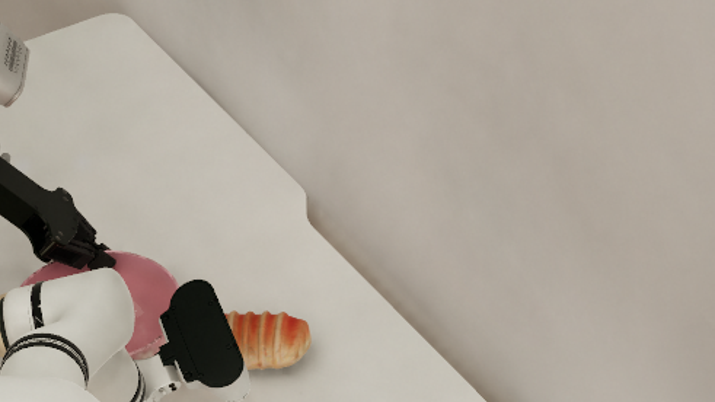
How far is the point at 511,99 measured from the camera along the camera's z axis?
1745mm

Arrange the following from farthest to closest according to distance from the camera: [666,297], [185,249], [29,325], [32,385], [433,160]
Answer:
[185,249] > [433,160] > [666,297] > [29,325] > [32,385]

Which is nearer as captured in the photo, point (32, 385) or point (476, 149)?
point (32, 385)

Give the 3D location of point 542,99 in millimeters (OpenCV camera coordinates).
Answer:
(149, -82, 1704)

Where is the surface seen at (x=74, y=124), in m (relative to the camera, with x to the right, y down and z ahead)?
(-0.301, -0.081, 2.242)

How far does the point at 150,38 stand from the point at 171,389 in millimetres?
848

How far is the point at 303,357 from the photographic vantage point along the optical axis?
1.962 metres

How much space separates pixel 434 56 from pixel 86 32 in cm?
66.5

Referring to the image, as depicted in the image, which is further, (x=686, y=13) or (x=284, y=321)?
(x=284, y=321)

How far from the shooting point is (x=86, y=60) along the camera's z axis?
2334 mm

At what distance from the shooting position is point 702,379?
164.7cm

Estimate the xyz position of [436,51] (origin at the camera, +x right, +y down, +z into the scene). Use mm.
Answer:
(68, -129, 1825)

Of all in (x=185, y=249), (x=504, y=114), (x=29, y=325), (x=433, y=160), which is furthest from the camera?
(x=185, y=249)

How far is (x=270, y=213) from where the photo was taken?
212.6 centimetres

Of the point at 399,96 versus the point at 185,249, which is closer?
the point at 399,96

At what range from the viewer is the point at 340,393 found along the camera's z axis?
192.5 cm

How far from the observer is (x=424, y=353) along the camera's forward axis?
196.7 cm

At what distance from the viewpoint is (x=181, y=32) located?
228.9 cm

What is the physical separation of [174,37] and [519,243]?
25.08 inches

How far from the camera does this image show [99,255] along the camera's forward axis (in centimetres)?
186.1

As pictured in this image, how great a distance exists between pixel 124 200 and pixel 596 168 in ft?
2.086

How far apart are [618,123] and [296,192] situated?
59.3cm

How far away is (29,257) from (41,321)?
63.1 centimetres
